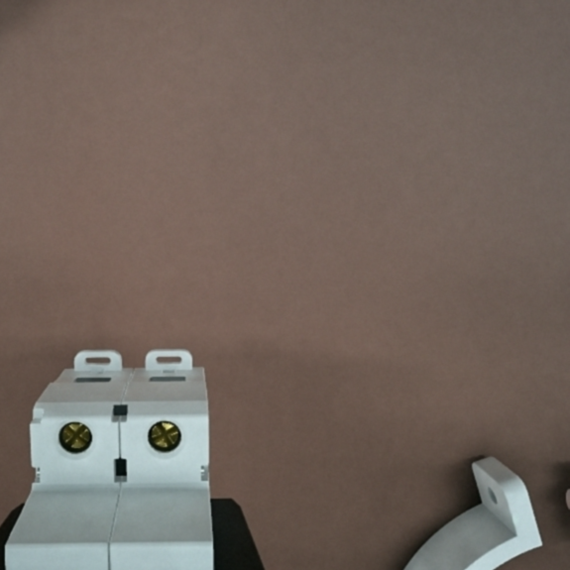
The straight-line distance between the gripper tips and the white curved bracket at <490, 523> is 13.2 centimeters.
